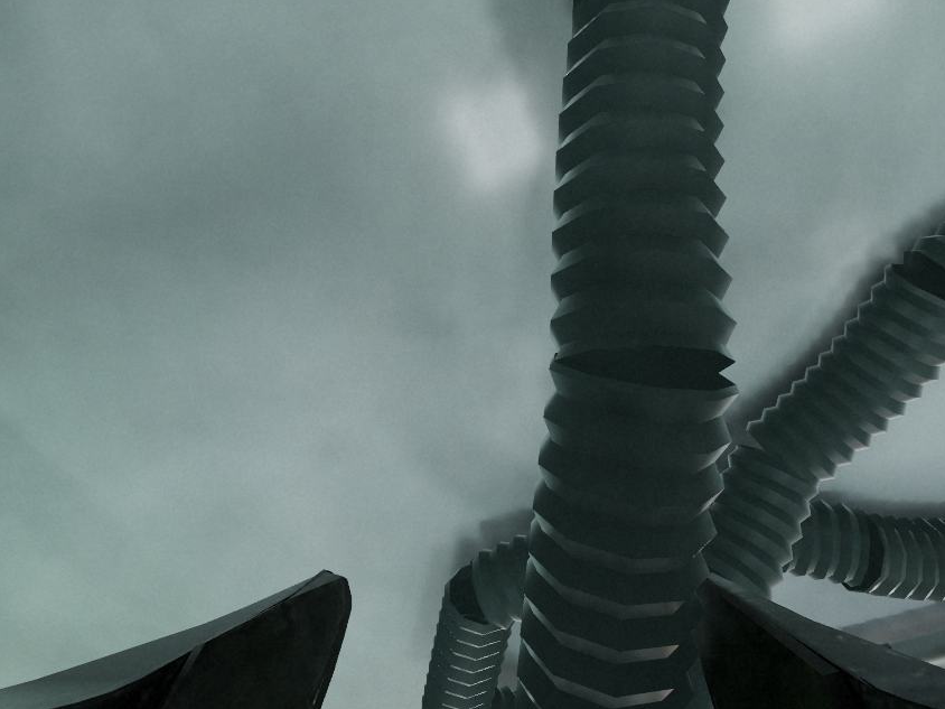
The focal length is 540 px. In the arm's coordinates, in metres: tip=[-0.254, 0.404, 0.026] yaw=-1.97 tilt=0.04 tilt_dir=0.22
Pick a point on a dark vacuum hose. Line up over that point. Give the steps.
Dark vacuum hose: pixel (624, 148)
Where the gripper would land: (532, 329)
Error right in the image ~ 0.020 m
Error up in the image ~ 0.088 m
Image right, in the arm's axes = (cos(yaw), sin(yaw)) = (cos(-1.97), sin(-1.97)) = (-0.389, -0.921)
Image up, in the arm's axes = (-sin(yaw), cos(yaw)) = (0.921, -0.389)
Move = error right * image right + error up * image up = 0.020 * (-0.389, -0.921) + 0.088 * (0.921, -0.389) = (0.073, -0.053) m
Target = tip + move = (-0.254, 0.404) + (0.073, -0.053) = (-0.181, 0.351) m
Distance to move = sqrt(0.073**2 + (-0.053)**2) = 0.090 m
Lined up already (within 0.02 m)? 0.090 >= 0.02, so no
